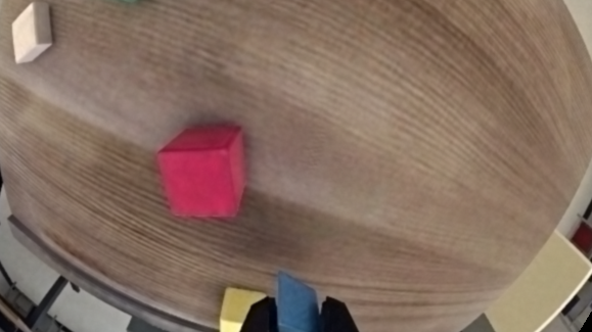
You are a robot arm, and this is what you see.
Give the straight-line distance between the red cube at 201,187 and the tool tip. (in centimetres) Answer: 7
Give the horizontal offset in the image from the fingertips to the white block at 30,35. (in centimetres) Positive means right. Answer: -15
Determine the axial distance between the fingertips and the white block at 30,35. (in centimetres) Answer: 3
